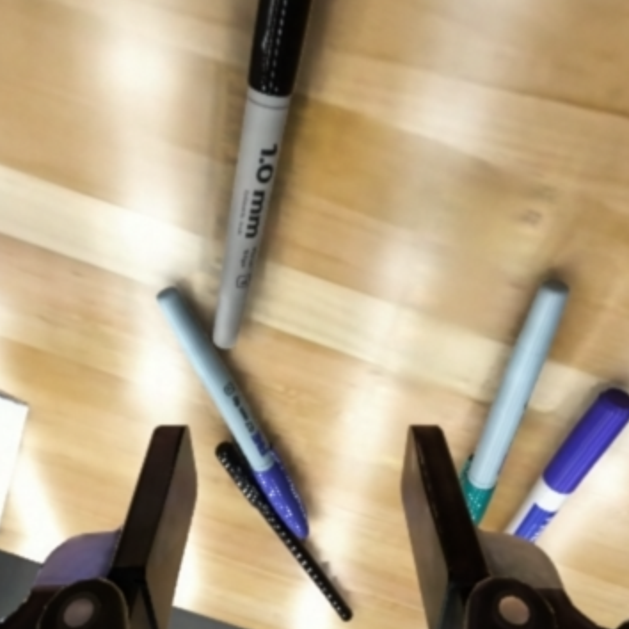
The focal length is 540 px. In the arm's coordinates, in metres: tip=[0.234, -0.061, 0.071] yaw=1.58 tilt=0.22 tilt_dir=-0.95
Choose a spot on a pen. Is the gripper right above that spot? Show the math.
Pen: pixel (233, 400)
Going straight down, the gripper lands at: (334, 285)
Error right in the image ≈ -0.034 m
Error up in the image ≈ -0.051 m
Image right, in the arm's axes = (cos(yaw), sin(yaw)) = (cos(1.58), sin(1.58)) = (-0.009, 1.000)
Image up, in the arm's axes = (-sin(yaw), cos(yaw)) = (-1.000, -0.009)
Move = error right · image right + error up · image up = -0.034 · (-0.009, 1.000) + (-0.051) · (-1.000, -0.009) = (0.051, -0.034) m
New position = tip + move = (0.234, -0.061) + (0.051, -0.034) = (0.285, -0.095) m
Distance to move = √(0.051² + (-0.034)²) = 0.061 m
Lined up (within 0.02 m)? 0.061 ≥ 0.02, so no
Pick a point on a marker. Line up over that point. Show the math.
Marker: pixel (267, 125)
Going straight down, the gripper lands at: (334, 285)
Error right in the image ≈ -0.018 m
Error up in the image ≈ 0.054 m
Image right, in the arm's axes = (cos(yaw), sin(yaw)) = (cos(1.58), sin(1.58)) = (-0.009, 1.000)
Image up, in the arm's axes = (-sin(yaw), cos(yaw)) = (-1.000, -0.009)
Move = error right · image right + error up · image up = -0.018 · (-0.009, 1.000) + 0.054 · (-1.000, -0.009) = (-0.054, -0.018) m
New position = tip + move = (0.234, -0.061) + (-0.054, -0.018) = (0.180, -0.079) m
Distance to move = √((-0.054)² + (-0.018)²) = 0.057 m
Already lined up (within 0.02 m)? 0.057 ≥ 0.02, so no
